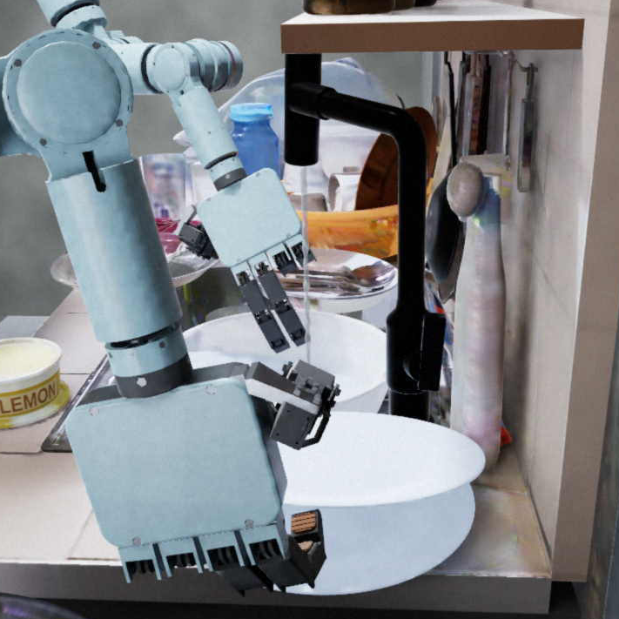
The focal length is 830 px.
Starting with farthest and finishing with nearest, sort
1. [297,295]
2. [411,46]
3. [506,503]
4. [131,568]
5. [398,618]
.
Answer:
1. [297,295]
2. [506,503]
3. [398,618]
4. [411,46]
5. [131,568]

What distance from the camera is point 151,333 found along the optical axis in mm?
439

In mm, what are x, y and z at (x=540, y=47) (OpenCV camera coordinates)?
(153, -174, 552)

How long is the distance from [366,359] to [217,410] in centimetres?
61.1

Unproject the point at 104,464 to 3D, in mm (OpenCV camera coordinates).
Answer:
(-114, 86, 464)

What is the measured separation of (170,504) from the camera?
1.534 feet

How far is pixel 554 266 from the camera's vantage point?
0.632m

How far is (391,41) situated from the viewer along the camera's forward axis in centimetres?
55.9

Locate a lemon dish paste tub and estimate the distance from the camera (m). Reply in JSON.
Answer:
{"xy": [28, 365], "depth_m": 0.889}

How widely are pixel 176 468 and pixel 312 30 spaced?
303 mm

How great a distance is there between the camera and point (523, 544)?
666mm

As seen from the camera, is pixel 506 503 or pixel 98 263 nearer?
pixel 98 263

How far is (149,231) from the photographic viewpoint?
0.429 metres

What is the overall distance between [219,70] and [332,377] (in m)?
0.648

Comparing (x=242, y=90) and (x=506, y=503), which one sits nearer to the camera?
(x=506, y=503)

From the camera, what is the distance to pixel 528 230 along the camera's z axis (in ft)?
2.431

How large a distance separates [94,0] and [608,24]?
92.4 centimetres

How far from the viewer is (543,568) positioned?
0.639m

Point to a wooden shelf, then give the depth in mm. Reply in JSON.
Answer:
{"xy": [487, 23], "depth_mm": 550}
